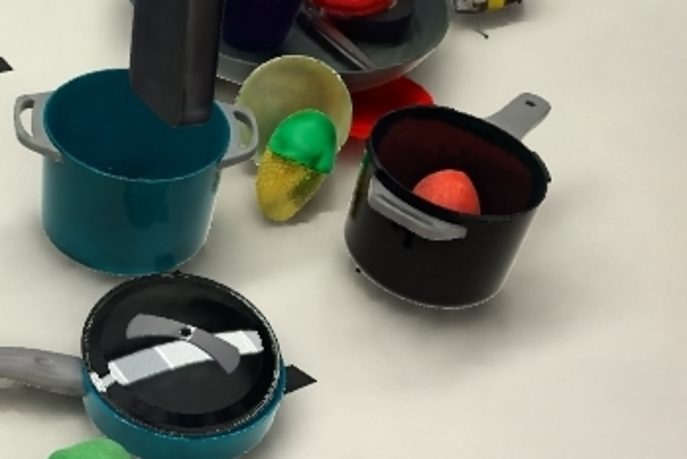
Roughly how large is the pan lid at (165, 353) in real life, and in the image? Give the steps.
Physical size ≈ 11.3 cm
Edges: (80, 353), (281, 353)
Size in pixels = 281 - 80 = 201 px
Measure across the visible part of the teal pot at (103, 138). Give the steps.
Physical size ≈ 12.5 cm
Edges: (18, 140), (215, 202)
Size in pixels = √((215 - 18)² + (202 - 140)²) = 207 px
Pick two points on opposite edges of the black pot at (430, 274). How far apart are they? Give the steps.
Physical size ≈ 10.8 cm
Edges: (360, 169), (536, 214)
Size in pixels = √((536 - 360)² + (214 - 169)²) = 182 px
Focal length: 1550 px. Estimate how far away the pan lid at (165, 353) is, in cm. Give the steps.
Distance from the camera = focal length × physical size / size in pixels = 1550 × 11.3 / 201 = 87.1 cm
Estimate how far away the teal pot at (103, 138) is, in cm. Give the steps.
Distance from the camera = focal length × physical size / size in pixels = 1550 × 12.5 / 207 = 93.6 cm
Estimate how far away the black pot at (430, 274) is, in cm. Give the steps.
Distance from the camera = focal length × physical size / size in pixels = 1550 × 10.8 / 182 = 92.0 cm
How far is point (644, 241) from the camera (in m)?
1.049
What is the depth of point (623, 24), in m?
1.266
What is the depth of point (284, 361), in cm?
91.0
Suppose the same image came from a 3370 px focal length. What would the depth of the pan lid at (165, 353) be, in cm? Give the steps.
Distance from the camera = focal length × physical size / size in pixels = 3370 × 11.3 / 201 = 189.5 cm
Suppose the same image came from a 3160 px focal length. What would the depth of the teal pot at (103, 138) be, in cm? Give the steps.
Distance from the camera = focal length × physical size / size in pixels = 3160 × 12.5 / 207 = 190.8 cm
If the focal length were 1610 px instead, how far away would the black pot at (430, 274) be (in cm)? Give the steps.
Distance from the camera = focal length × physical size / size in pixels = 1610 × 10.8 / 182 = 95.5 cm
